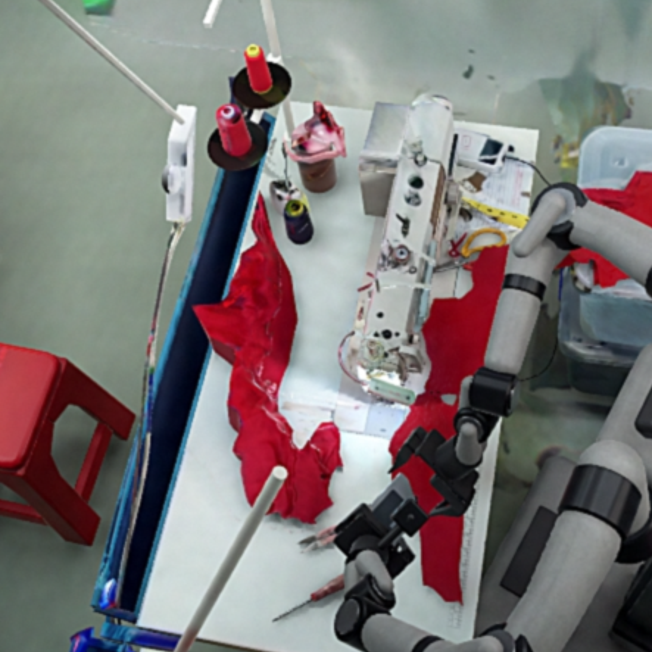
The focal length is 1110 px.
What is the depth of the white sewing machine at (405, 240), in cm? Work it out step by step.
Real size ≈ 62.2 cm
Edges: (384, 438), (420, 101)
Size in pixels = √((420 − 384)² + (438 − 101)²) = 339 px
Depth = focal length × real size ÷ size in pixels = 1110 × 62.2 ÷ 339 = 203.7 cm
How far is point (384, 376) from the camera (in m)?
1.846
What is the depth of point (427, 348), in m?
2.047
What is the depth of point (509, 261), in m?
1.657
